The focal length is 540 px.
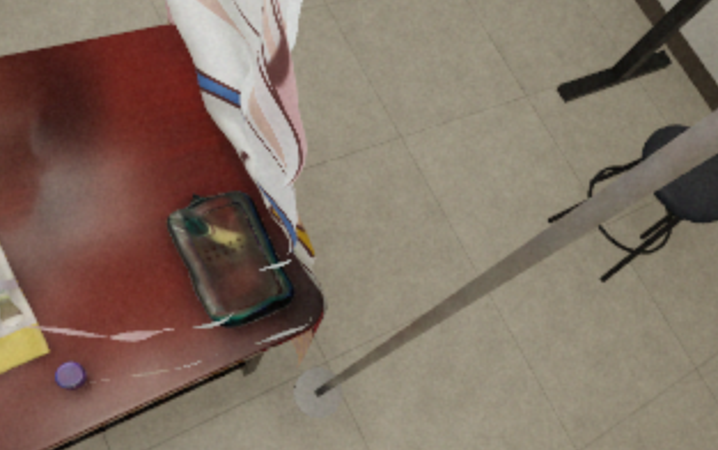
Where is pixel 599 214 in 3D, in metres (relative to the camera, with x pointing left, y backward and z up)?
(-0.183, -0.405, 0.006)

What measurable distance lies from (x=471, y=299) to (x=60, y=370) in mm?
541

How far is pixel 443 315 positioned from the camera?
0.677 meters

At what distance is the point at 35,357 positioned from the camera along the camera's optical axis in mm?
724

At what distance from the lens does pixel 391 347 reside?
2.862 ft

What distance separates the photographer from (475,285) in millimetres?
585

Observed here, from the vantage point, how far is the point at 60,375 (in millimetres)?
706

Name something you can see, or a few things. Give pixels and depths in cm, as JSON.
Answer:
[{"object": "dark translucent pouch", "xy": [242, 246], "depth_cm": 83.7}]

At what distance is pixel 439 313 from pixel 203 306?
0.354 metres

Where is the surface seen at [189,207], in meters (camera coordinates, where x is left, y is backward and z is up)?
(0.258, -0.841, 0.023)

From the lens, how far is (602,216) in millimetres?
405

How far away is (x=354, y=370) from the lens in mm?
1095

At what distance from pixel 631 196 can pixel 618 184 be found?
1.3cm

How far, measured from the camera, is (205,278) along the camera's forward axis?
0.800 m
